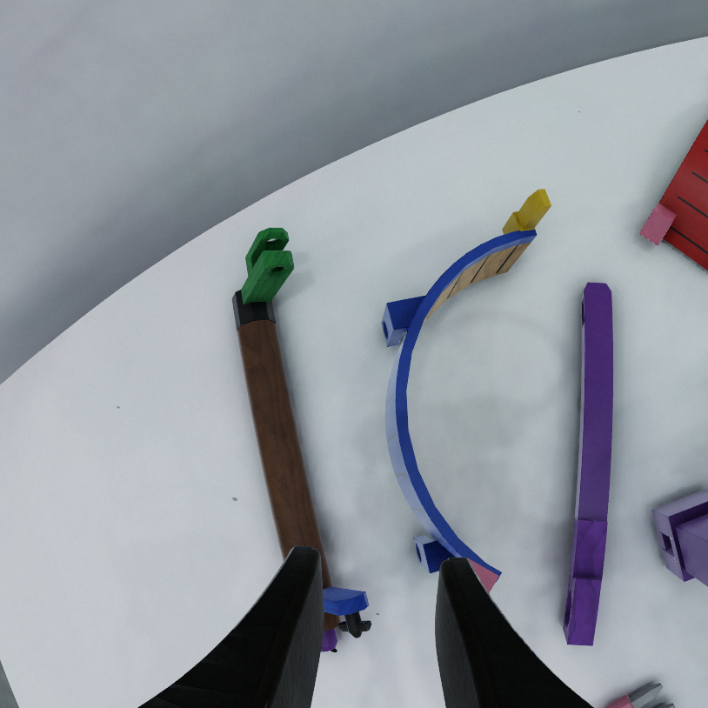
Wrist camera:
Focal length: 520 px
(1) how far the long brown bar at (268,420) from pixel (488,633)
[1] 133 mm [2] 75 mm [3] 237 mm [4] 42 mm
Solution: [3] 237 mm
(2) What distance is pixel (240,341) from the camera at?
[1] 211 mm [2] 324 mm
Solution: [2] 324 mm
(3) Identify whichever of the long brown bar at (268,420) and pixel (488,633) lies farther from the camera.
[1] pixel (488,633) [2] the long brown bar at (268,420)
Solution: [2] the long brown bar at (268,420)
